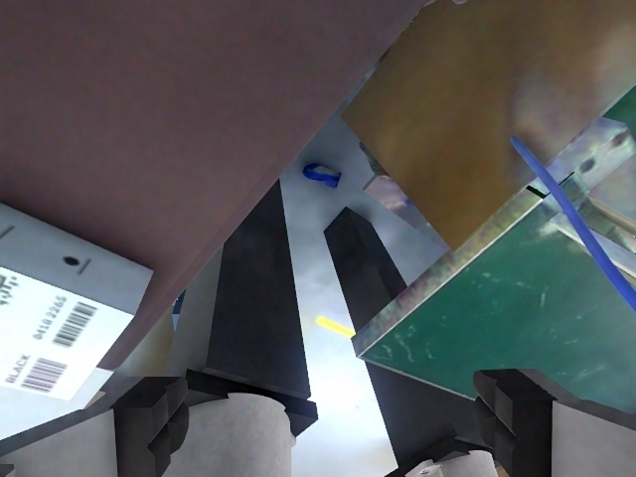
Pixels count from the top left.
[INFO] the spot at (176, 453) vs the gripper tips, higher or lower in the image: Lower.
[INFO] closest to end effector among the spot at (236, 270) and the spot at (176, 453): The spot at (176, 453).
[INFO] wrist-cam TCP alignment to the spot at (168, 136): Left by 71 millimeters; up by 86 millimeters.
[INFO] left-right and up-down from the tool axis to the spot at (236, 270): Left by 133 millimeters; down by 26 millimeters.
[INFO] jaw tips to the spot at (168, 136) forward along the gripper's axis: 57 millimeters.
